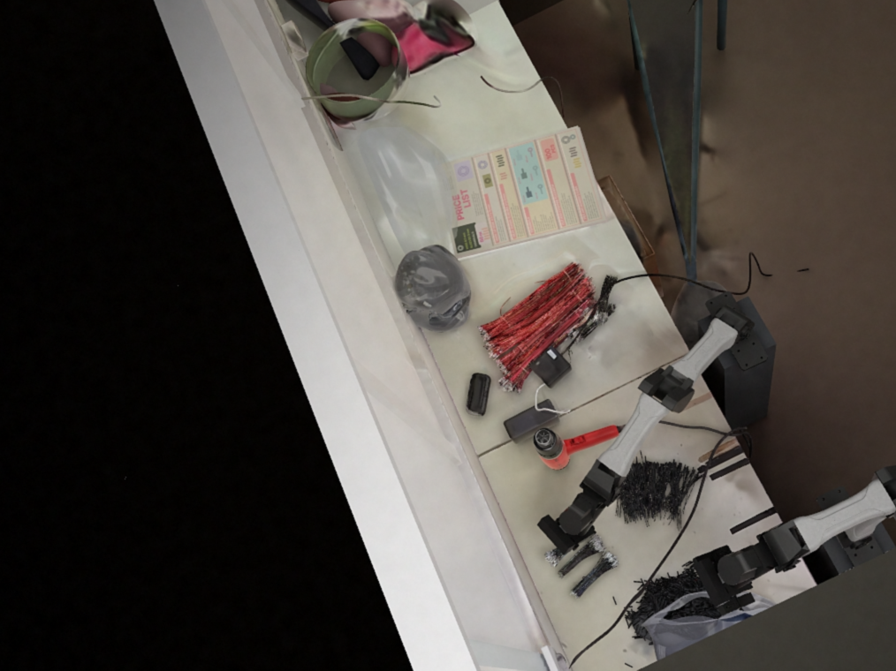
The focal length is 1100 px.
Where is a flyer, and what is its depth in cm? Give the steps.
Position in the image: (500, 197)
Edge pixels: (457, 207), (593, 173)
Apparent span = √((593 − 457)² + (207 − 173)²) = 140 px
Actual span ≈ 37.6 cm
Depth = focal length × actual span ÷ apparent span = 1100 × 37.6 ÷ 140 = 295.4 cm
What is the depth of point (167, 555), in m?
3.628
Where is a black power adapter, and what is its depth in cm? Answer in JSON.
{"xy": [544, 370], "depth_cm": 273.2}
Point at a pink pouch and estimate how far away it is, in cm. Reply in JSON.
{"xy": [459, 28], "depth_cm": 311.9}
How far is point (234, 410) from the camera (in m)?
3.745
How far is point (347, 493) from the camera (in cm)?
158.4
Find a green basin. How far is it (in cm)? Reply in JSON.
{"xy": [324, 60], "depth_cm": 316.9}
